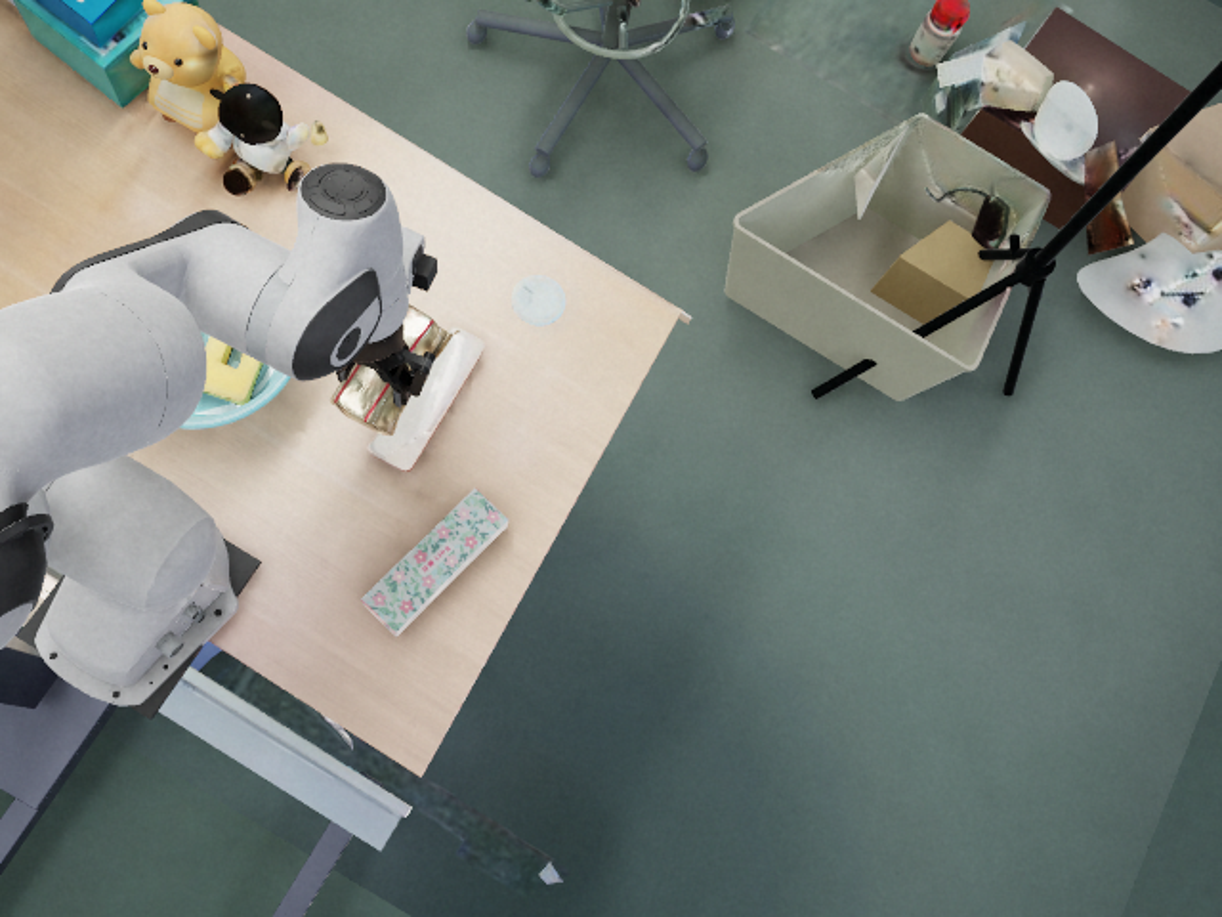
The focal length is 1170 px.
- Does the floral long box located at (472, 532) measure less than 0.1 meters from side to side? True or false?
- true
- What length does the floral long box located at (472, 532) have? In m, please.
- 0.18 meters
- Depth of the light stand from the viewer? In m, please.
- 2.01 meters
